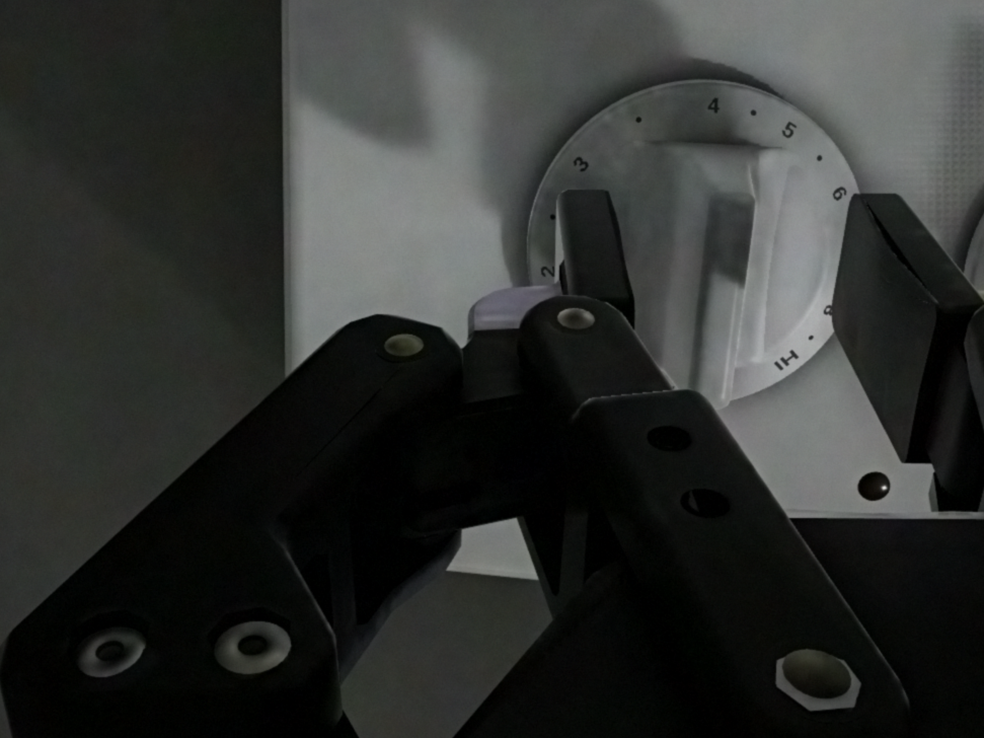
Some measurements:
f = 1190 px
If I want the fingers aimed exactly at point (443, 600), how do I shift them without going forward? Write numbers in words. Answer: Left: five centimetres; down: fifteen centimetres.
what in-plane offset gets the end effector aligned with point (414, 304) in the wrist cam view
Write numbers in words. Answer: Left: five centimetres; down: two centimetres.
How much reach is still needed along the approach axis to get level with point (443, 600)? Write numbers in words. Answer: Nine centimetres.
